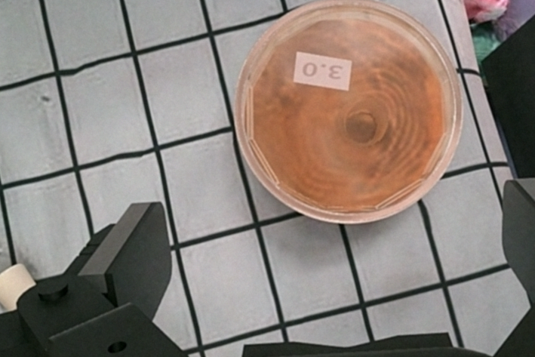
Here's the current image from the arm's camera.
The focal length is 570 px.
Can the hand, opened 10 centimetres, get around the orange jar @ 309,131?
yes
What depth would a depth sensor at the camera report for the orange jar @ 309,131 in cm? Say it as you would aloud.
twenty-one centimetres
